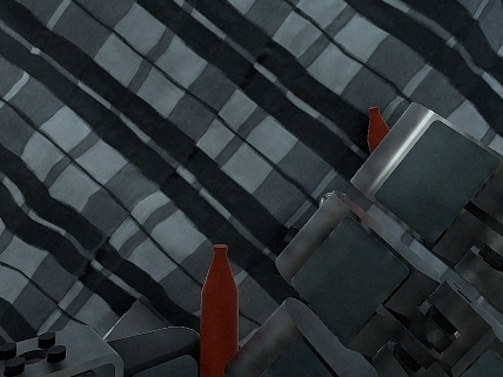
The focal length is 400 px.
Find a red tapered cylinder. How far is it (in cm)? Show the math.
Location: (219, 335)
Edges: (199, 334), (238, 334)
Size in pixels = 238 - 199 = 39 px
True size ≈ 1.1 cm
Distance from the camera = focal length * true size / size in pixels = 400 * 1.1 / 39 = 11.3 cm
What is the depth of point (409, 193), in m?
0.086
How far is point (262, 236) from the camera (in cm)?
17.3
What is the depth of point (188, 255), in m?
0.175
